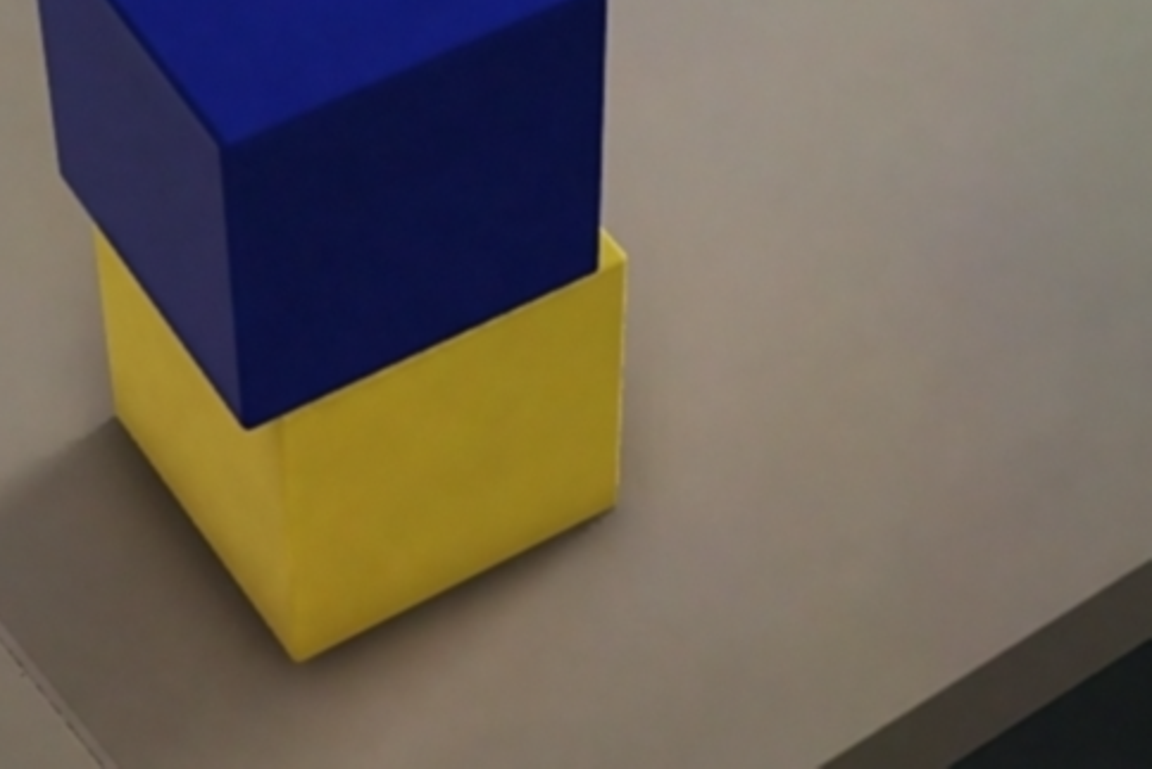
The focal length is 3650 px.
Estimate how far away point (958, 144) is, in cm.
63.4
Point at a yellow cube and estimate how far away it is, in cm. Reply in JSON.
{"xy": [460, 410], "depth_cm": 54.4}
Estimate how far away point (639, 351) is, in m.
0.606
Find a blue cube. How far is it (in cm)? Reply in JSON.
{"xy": [436, 63], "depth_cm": 48.7}
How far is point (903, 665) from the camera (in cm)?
56.2
